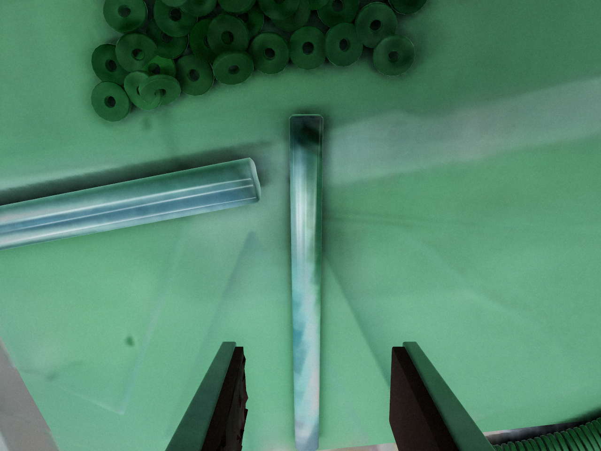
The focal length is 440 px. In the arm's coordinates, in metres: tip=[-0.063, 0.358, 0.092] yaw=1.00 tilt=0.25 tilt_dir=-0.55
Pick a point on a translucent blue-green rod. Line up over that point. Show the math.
Translucent blue-green rod: at (305, 125)
Where the gripper would land: (315, 316)
Gap right in the image ≈ -0.004 m
Gap up in the image ≈ 0.060 m
Image right, in the arm's axes = (cos(yaw), sin(yaw)) = (cos(1.00), sin(1.00)) = (0.540, 0.841)
Image up, in the arm's axes = (-sin(yaw), cos(yaw)) = (-0.841, 0.540)
Move = gap right · image right + gap up · image up = -0.004 · (0.540, 0.841) + 0.060 · (-0.841, 0.540) = (-0.053, 0.029) m
New position = tip + move = (-0.063, 0.358) + (-0.053, 0.029) = (-0.116, 0.387) m
Distance to move = √((-0.053)² + 0.029²) = 0.060 m
Lined up to begin with (within 0.02 m)? 0.060 ≥ 0.02, so no
